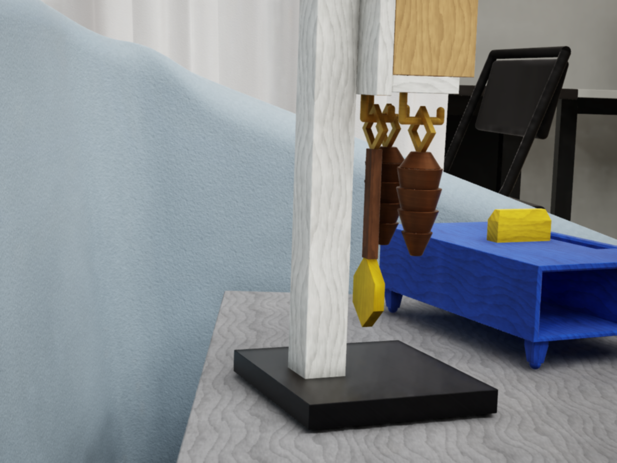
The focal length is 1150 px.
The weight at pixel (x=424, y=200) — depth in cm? 56.3 cm
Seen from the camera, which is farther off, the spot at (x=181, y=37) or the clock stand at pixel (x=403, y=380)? the spot at (x=181, y=37)
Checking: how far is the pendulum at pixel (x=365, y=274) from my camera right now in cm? 58.6 cm
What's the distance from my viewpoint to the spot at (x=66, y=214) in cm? 78.9 cm
